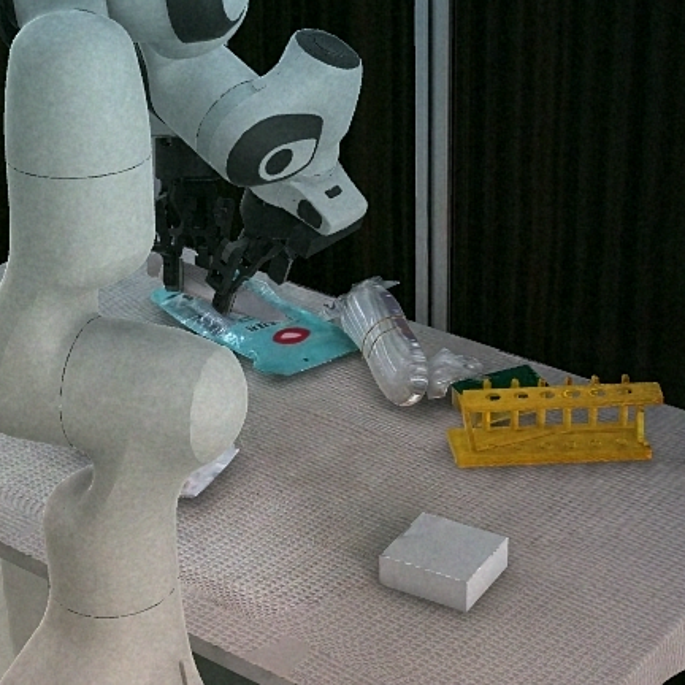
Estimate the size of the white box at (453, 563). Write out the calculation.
Actual size ≈ 10.7 cm
Edge pixels: (391, 543), (495, 577)
Size in the image = √((495 − 391)² + (577 − 543)²) = 109 px
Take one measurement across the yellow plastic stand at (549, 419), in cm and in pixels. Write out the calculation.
Actual size ≈ 19.3 cm
Edge pixels: (464, 423), (643, 416)
Size in the image = √((643 − 464)² + (423 − 416)²) = 179 px
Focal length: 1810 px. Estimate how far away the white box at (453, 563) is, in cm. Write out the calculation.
Depth = focal length × actual size / size in the image = 1810 × 10.7 / 109 = 177.7 cm
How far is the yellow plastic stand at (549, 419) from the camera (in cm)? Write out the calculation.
Depth = focal length × actual size / size in the image = 1810 × 19.3 / 179 = 195.2 cm
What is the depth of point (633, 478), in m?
1.931
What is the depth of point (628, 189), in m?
2.170
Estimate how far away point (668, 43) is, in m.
2.073
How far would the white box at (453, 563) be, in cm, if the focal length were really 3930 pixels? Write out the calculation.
Depth = focal length × actual size / size in the image = 3930 × 10.7 / 109 = 385.8 cm
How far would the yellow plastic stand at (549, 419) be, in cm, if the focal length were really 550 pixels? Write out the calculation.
Depth = focal length × actual size / size in the image = 550 × 19.3 / 179 = 59.3 cm
